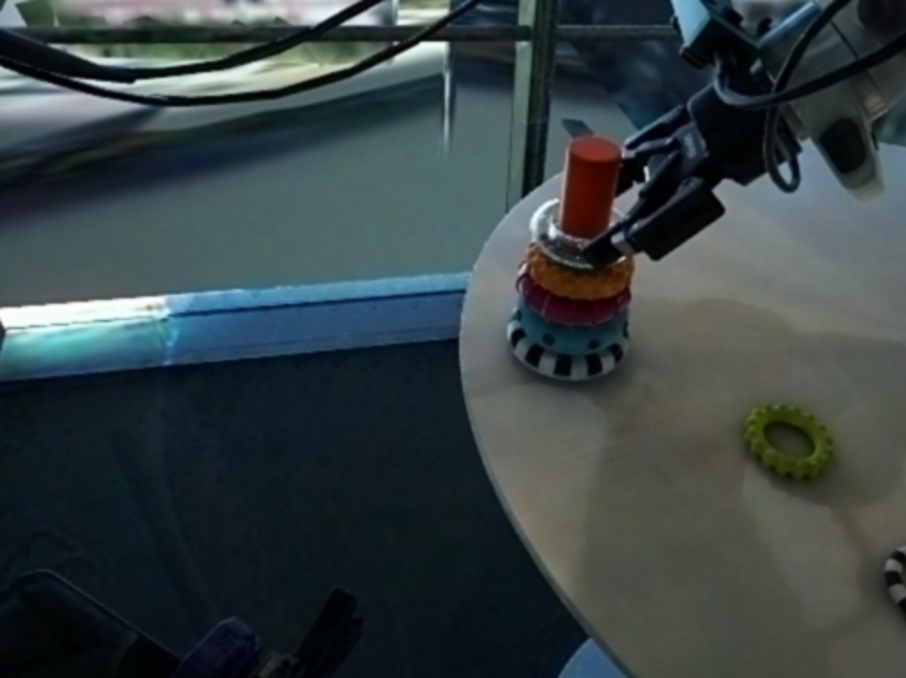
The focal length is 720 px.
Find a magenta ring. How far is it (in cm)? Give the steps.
Position in the image: (552, 304)
Edge pixels: (517, 288), (623, 308)
Span in the image = sqrt((623 - 517)^2 + (308 - 288)^2) = 108 px
Real span ≈ 8.7 cm
Distance = focal length * real span / span in the image = 720 * 8.7 / 108 = 58.0 cm
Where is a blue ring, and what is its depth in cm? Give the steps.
Position in the image: (574, 344)
Edge pixels: (517, 321), (625, 332)
Span in the image = sqrt((625 - 517)^2 + (332 - 321)^2) = 109 px
Real span ≈ 9.0 cm
Distance = focal length * real span / span in the image = 720 * 9.0 / 109 = 59.4 cm
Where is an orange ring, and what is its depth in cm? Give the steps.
Position in the image: (613, 279)
Edge pixels: (526, 265), (629, 282)
Span in the image = sqrt((629 - 526)^2 + (282 - 265)^2) = 104 px
Real span ≈ 8.2 cm
Distance = focal length * real span / span in the image = 720 * 8.2 / 104 = 56.8 cm
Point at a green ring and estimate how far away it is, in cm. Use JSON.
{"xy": [816, 434], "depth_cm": 56.7}
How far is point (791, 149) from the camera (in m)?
0.445
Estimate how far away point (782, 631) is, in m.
0.446
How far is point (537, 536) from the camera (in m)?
0.486
